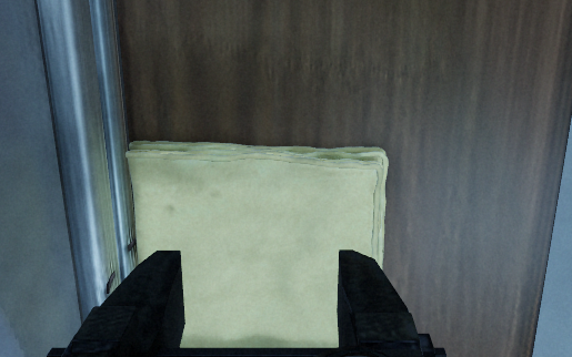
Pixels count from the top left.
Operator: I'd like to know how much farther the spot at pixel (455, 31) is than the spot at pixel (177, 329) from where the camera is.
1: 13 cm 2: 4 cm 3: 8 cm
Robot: 2
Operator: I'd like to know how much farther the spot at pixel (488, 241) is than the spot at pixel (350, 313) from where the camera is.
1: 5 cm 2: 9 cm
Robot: 2
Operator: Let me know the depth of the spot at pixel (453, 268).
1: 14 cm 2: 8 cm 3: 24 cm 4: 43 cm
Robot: 3
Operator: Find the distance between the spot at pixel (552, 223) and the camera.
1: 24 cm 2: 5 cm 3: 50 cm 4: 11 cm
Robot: 1
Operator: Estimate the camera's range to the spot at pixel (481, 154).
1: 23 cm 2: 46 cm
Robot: 1
